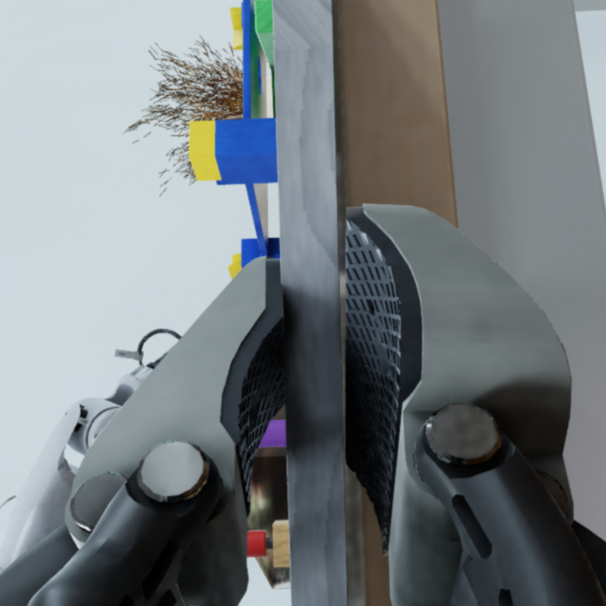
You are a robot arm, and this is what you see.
quick check: the panel at [317, 148] or the dried brown sprigs at [226, 101] closer to cam?
1) the dried brown sprigs
2) the panel
2
Guess how far the spot at [155, 421] is from the lens.
1) 189 millimeters
2) 98 millimeters
2
How far off is the panel at [317, 148] from the dried brown sprigs at [226, 101]?
1) 262 millimeters
2) 516 millimeters
3) 1993 millimeters
4) 1014 millimeters
4
Of the spot at [501, 423] and the spot at [337, 336], which lies nearer to the camera?
1) the spot at [501, 423]
2) the spot at [337, 336]
1
Find the distance between the spot at [198, 133] and the camera.
1) 230 millimeters
2) 421 millimeters
2
Need depth of the spot at [242, 560] from the camera.
1) 65 millimeters
2) 99 millimeters
3) 234 millimeters
4) 153 millimeters
2
Now determine: the spot at [436, 476] or the spot at [327, 593], which is farther from the camera?
1) the spot at [327, 593]
2) the spot at [436, 476]
1
